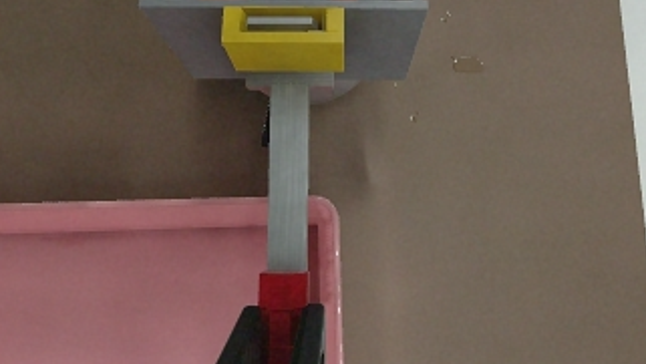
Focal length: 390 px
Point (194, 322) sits 27.6 centimetres from the camera.
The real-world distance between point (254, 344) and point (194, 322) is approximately 19.3 centimetres.
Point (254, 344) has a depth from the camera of 10.4 centimetres.
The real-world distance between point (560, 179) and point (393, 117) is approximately 13.9 centimetres.
